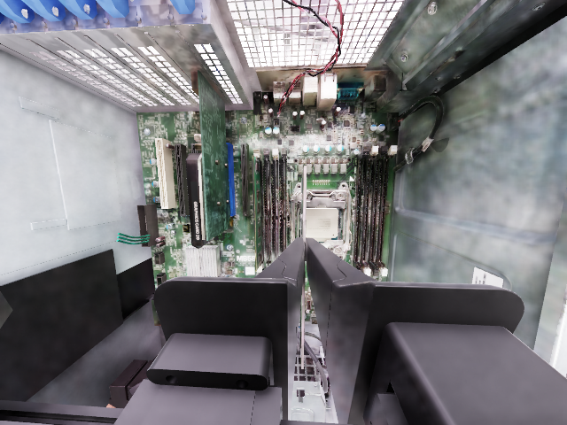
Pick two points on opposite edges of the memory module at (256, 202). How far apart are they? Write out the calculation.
Real size ≈ 13.3 cm
Edge pixels: (255, 156), (259, 266)
Size in the image = √((259 - 255)² + (266 - 156)²) = 110 px
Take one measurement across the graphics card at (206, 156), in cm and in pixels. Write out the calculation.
Real size ≈ 14.8 cm
Edge pixels: (203, 75), (210, 241)
Size in the image = √((210 - 203)² + (241 - 75)²) = 166 px
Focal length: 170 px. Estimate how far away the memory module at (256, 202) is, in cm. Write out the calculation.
Depth = focal length · real size / size in the image = 170 · 13.3 / 110 = 20.6 cm
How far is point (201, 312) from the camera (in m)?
0.037
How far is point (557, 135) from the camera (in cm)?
8.8
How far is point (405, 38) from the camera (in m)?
0.137
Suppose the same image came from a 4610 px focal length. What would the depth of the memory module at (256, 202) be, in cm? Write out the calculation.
Depth = focal length · real size / size in the image = 4610 · 13.3 / 110 = 557.4 cm
